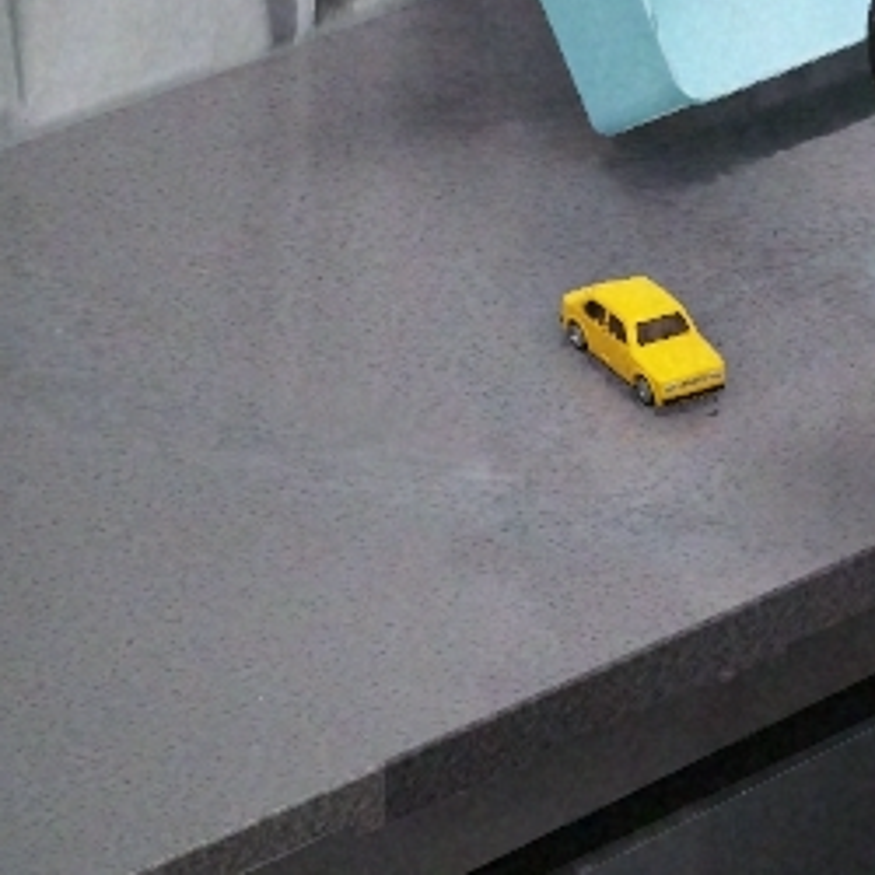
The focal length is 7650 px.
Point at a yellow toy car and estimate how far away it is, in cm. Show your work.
Location: (603, 327)
Opposite edges: (583, 290), (713, 395)
Size in the image = √((713 - 583)² + (395 - 290)²) = 167 px
Real size ≈ 9.5 cm
Depth = focal length · real size / size in the image = 7650 · 9.5 / 167 = 435.2 cm
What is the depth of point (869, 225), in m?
4.306
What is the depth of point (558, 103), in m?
4.412
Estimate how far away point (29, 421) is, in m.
4.049
